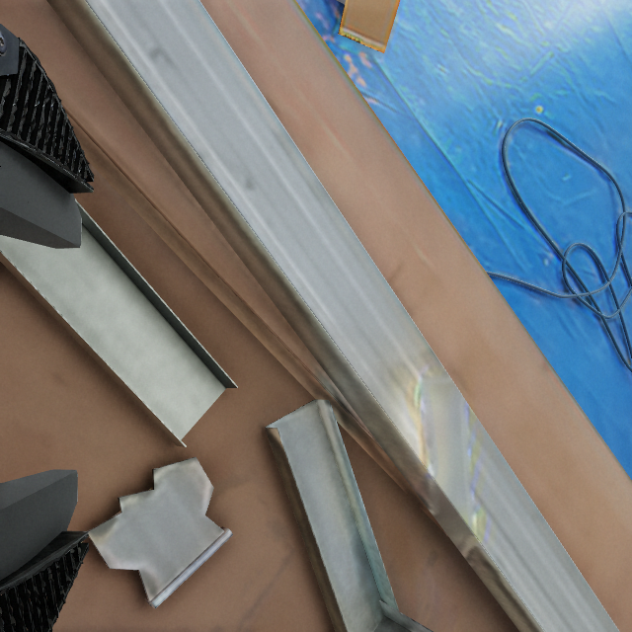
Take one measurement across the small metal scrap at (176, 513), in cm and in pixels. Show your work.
True span: about 5.0 cm
Opposite edges: (120, 568), (210, 482)
Span in the image = sqrt((210 - 120)^2 + (568 - 482)^2) = 124 px
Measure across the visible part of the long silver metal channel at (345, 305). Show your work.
True span: about 5.2 cm
Opposite edges: (301, 339), (384, 277)
Span in the image = sqrt((384 - 301)^2 + (339 - 277)^2) = 104 px
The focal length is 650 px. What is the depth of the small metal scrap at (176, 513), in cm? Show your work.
Distance = focal length * true span / span in the image = 650 * 5.0 / 124 = 26.2 cm
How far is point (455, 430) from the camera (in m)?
0.34
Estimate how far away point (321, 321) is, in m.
0.29
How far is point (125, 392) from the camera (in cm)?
27.3
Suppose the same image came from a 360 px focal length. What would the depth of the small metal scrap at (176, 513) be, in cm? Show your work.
Distance = focal length * true span / span in the image = 360 * 5.0 / 124 = 14.5 cm
